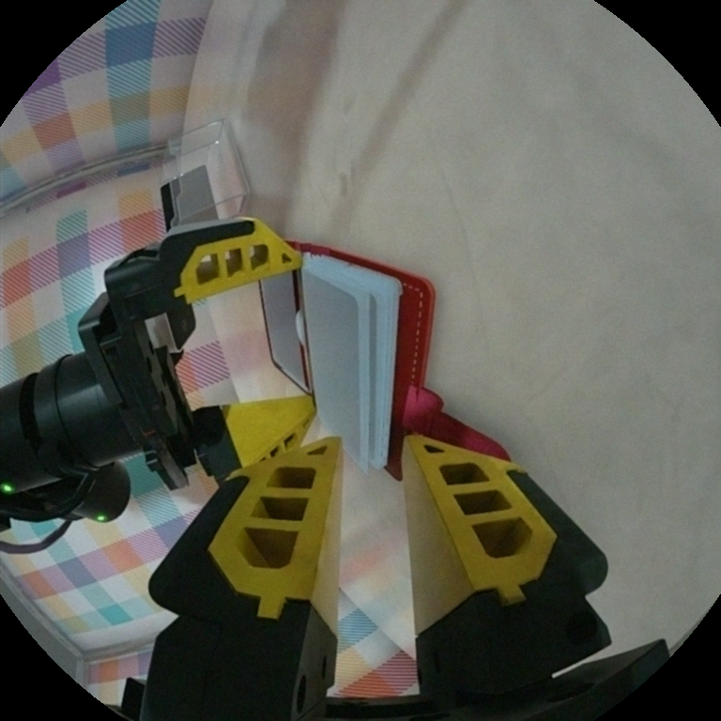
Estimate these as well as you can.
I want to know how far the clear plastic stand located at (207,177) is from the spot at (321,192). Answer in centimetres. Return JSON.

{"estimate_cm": 13.5}

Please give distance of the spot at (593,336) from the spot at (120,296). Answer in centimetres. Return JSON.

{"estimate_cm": 13.2}

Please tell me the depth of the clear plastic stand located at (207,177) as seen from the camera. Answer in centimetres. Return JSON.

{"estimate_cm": 17.8}

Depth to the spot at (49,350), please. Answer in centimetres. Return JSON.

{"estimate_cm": 38.6}

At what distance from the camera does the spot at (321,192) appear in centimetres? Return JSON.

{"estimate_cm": 11.9}

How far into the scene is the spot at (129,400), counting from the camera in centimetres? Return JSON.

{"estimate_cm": 8.7}

